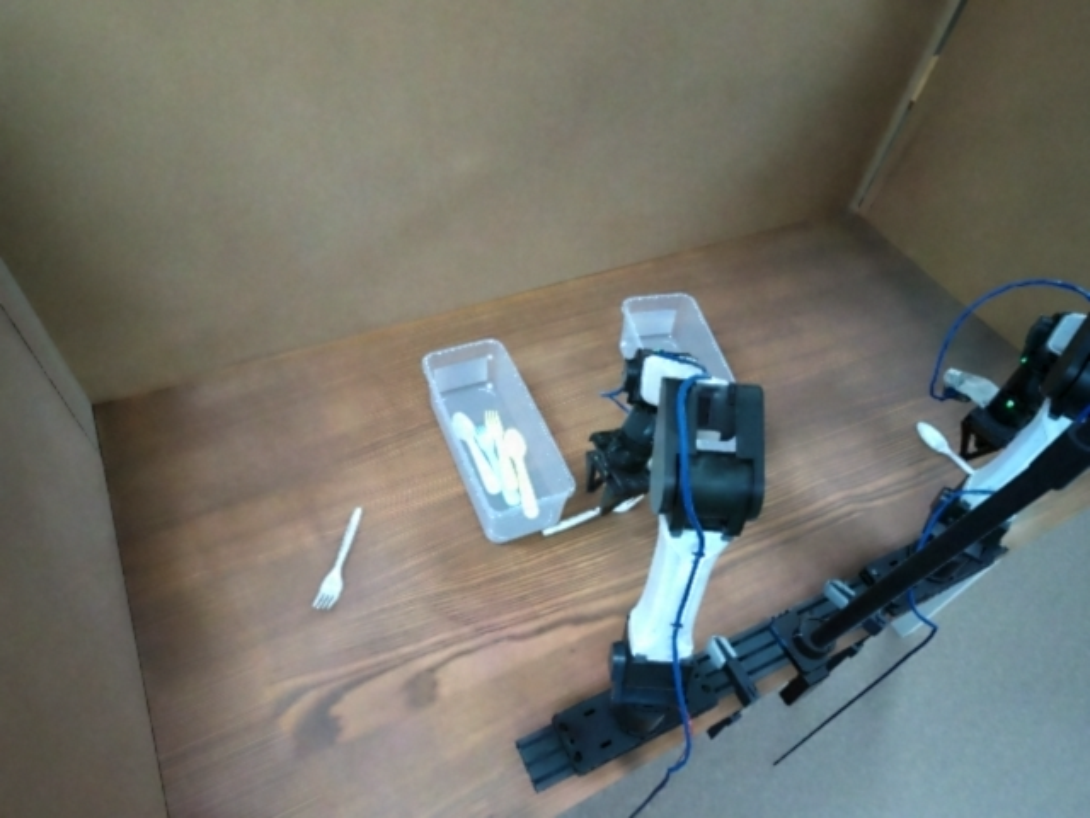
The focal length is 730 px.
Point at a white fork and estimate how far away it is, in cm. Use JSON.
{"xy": [327, 587], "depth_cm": 98.1}
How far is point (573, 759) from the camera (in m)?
0.842
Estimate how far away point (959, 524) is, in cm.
68.3
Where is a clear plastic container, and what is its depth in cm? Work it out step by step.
Pixel: (482, 372)
Endpoints: (451, 456), (541, 418)
Size in pixels = √((541 − 451)² + (456 − 418)²) = 98 px
True size ≈ 14.8 cm
Depth = focal length × true size / size in pixels = 730 × 14.8 / 98 = 110.2 cm
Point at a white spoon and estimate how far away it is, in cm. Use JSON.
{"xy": [493, 484], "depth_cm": 109.9}
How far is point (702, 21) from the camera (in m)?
1.128
